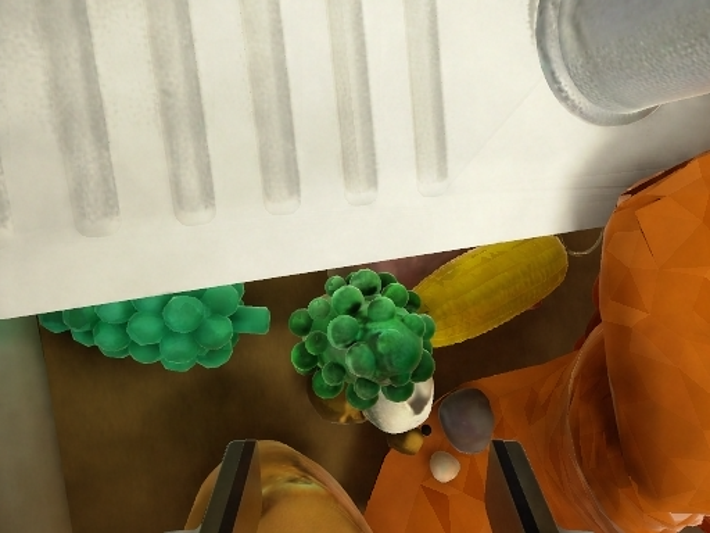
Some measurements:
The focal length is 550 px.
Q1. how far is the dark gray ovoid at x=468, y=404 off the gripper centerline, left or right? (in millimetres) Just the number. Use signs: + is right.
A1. 36

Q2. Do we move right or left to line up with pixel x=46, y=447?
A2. left

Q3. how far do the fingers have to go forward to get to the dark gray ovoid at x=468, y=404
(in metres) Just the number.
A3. 0.053

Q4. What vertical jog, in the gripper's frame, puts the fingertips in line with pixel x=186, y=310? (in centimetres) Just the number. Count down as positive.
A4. -2.5

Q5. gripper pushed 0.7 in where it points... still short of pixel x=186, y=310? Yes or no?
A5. yes

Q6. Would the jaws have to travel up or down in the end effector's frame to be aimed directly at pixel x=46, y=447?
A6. down

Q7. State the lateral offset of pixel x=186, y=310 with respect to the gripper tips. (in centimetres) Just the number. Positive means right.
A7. -5.9

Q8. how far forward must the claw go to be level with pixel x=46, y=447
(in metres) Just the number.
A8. 0.037

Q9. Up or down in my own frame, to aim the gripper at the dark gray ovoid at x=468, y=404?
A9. down

